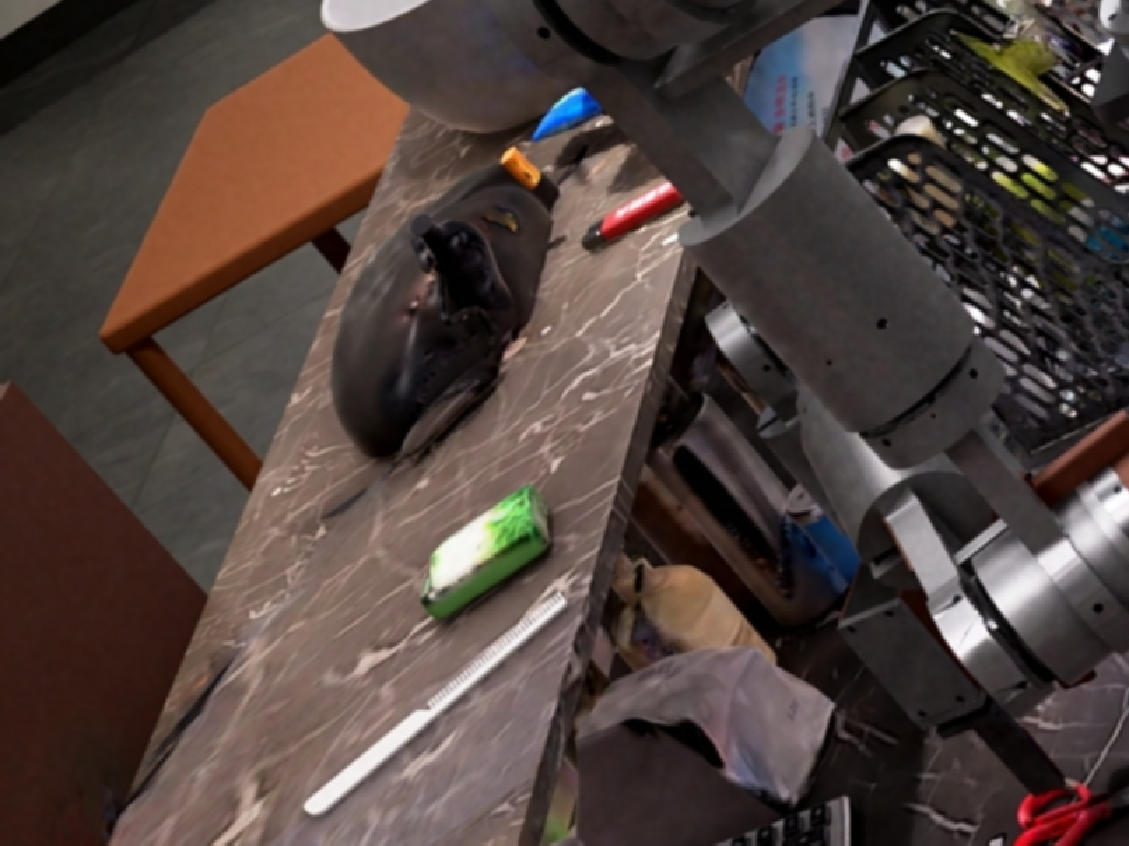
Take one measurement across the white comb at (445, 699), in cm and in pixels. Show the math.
Actual size: about 18.4 cm
Edges: (308, 813), (565, 600)
Size in pixels = sqrt((565 - 308)^2 + (813 - 600)^2) = 334 px
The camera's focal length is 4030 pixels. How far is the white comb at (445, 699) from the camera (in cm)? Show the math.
Distance = focal length * actual size / size in pixels = 4030 * 18.4 / 334 = 222.0 cm
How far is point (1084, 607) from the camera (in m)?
1.91
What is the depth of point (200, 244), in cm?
467.0
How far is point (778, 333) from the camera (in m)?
1.87
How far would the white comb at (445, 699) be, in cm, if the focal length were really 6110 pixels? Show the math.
Distance = focal length * actual size / size in pixels = 6110 * 18.4 / 334 = 336.6 cm
